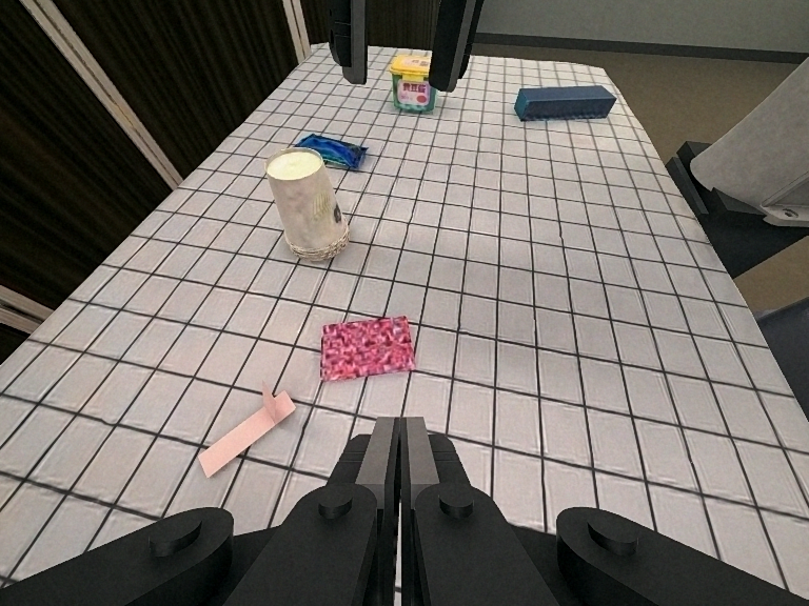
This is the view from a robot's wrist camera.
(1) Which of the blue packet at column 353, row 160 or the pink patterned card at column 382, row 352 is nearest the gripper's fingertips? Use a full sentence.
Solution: Of the two candidates, the blue packet at column 353, row 160 and the pink patterned card at column 382, row 352, the one nearest the TCP is the pink patterned card.
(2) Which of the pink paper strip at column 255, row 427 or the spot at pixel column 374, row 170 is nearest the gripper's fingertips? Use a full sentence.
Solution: Of the two candidates, the pink paper strip at column 255, row 427 and the spot at pixel column 374, row 170, the one nearest the TCP is the pink paper strip at column 255, row 427.
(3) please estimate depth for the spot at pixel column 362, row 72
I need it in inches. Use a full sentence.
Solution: Relative to the camera, the spot at pixel column 362, row 72 sits at a depth of 5.2 in.
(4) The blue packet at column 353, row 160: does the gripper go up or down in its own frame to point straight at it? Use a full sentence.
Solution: To aim directly at the blue packet at column 353, row 160, the end effector must shift, in its own frame, up.
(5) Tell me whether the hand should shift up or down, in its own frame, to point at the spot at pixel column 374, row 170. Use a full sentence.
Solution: To aim directly at the spot at pixel column 374, row 170, the end effector must shift, in its own frame, up.
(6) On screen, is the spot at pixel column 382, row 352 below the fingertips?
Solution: No.
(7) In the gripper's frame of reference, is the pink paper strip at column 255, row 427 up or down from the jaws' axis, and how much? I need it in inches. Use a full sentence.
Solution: The up/down offset of the pink paper strip at column 255, row 427 from the tool axis, in the end effector's frame, is 1.8 in down.
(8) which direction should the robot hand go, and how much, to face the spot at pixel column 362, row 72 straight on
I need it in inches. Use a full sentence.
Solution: You point straight at the spot at pixel column 362, row 72 after moving 0.7 in left and 6.2 in up.
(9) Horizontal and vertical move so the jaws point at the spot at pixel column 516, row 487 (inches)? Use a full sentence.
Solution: Lining the jaws up with the spot at pixel column 516, row 487 requires a translation of 3.3 in right and 3.3 in down.
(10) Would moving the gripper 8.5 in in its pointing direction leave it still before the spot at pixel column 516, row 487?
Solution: no
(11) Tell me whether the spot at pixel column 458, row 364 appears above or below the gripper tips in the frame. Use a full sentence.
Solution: In the frame, the spot at pixel column 458, row 364 is above the gripper tips.
